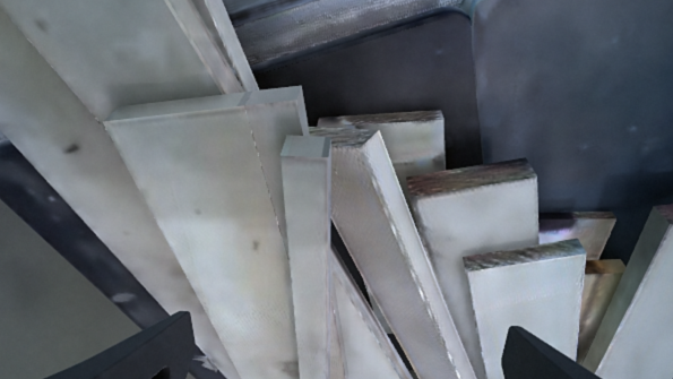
1. Depth to the wooden board at (179, 157), please. Give it in cm.
17.1cm or so.
2. What's the range from the camera to the long board at (216, 10) (cm)?
Maybe 17.2cm.
3. The surface at (578, 350) nearer to the lens than the surface at (201, 153)?
No.
4. Length of the straight line joining the wooden board at (179, 157) and the surface at (514, 28) (cm)?
Somewhere around 17.2cm.
